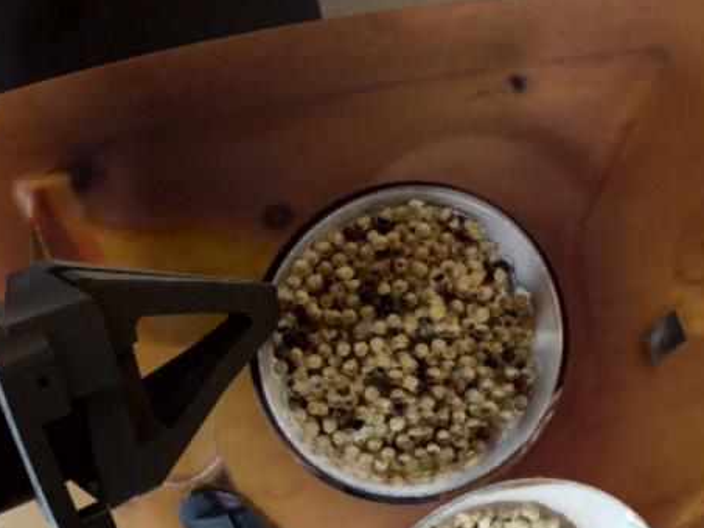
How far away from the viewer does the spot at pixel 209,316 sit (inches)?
9.8 in
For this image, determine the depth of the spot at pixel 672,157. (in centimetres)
27.0 cm
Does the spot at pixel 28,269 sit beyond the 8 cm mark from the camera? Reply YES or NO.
YES
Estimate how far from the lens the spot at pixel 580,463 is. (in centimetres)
26.4 cm
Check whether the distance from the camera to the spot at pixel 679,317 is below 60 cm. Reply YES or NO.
YES
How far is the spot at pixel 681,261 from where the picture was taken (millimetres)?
270 mm
